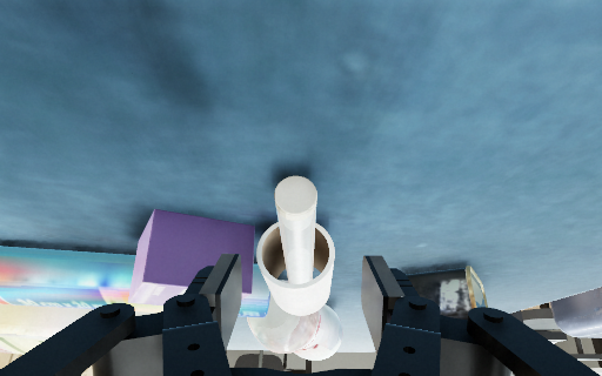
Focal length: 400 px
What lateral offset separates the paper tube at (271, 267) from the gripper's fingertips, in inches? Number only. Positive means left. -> 0.9
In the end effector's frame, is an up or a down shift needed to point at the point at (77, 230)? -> down
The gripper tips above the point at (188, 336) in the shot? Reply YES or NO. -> YES
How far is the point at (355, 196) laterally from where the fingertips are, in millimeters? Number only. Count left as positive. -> -30
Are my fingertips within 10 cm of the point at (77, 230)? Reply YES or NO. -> NO
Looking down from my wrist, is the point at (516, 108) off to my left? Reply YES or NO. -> NO
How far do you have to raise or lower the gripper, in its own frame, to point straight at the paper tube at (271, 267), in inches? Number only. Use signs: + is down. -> 2.0
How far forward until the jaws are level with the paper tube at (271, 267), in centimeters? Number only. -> 13.5
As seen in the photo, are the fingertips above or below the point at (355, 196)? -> below
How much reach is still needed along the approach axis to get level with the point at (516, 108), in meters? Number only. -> 0.017
